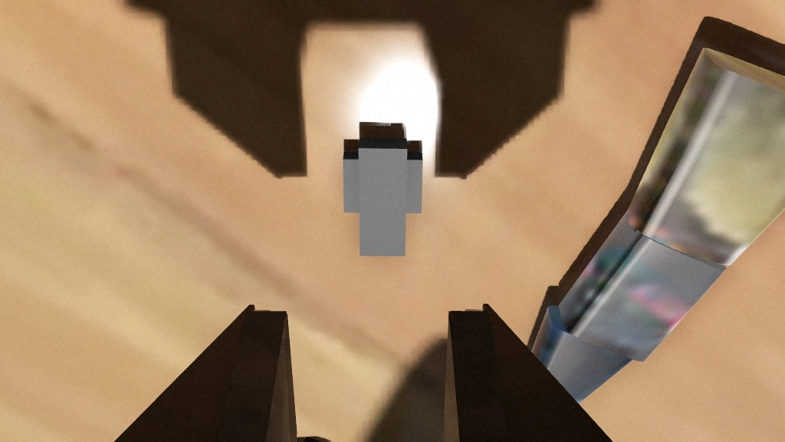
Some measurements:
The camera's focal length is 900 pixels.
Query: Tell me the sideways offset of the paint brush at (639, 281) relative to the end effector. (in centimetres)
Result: right: 5.2
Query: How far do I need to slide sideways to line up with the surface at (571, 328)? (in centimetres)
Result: right: 4.0
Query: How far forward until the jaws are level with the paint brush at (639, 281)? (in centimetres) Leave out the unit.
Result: 3.6
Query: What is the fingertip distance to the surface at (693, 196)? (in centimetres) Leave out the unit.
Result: 7.0
